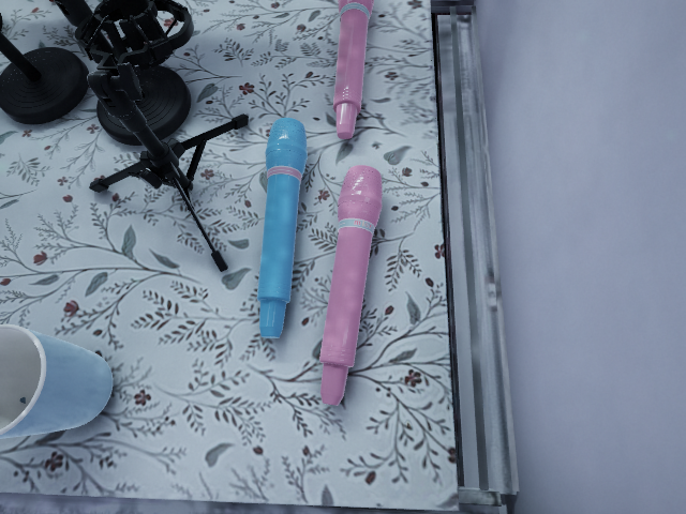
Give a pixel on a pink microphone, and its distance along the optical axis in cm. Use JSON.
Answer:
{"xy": [347, 287], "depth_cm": 40.5}

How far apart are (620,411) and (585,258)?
9.5 centimetres

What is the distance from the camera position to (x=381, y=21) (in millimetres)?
565

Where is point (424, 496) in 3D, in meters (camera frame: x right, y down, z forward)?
(0.071, 0.207, 0.373)

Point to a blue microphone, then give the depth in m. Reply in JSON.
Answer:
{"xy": [283, 195], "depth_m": 0.442}

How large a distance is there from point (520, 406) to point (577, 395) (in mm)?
117

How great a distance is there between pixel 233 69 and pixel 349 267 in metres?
0.323

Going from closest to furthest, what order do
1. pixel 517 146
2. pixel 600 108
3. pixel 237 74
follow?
1. pixel 600 108
2. pixel 517 146
3. pixel 237 74

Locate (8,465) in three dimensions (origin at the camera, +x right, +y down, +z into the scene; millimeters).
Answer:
(-312, 194, 402)

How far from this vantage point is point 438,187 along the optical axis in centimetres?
47.6

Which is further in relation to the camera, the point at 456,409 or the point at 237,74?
the point at 237,74

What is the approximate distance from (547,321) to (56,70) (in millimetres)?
628

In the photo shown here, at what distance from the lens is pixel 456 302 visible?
0.471 meters

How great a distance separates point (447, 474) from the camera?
378 mm

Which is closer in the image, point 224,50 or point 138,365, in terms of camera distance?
point 138,365

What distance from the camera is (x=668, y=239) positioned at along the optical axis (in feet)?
0.666

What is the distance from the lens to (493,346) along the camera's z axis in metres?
0.451

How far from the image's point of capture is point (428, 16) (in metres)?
0.563

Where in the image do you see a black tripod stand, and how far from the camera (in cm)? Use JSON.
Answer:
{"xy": [123, 88], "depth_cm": 33.1}

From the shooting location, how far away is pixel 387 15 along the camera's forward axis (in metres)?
0.568
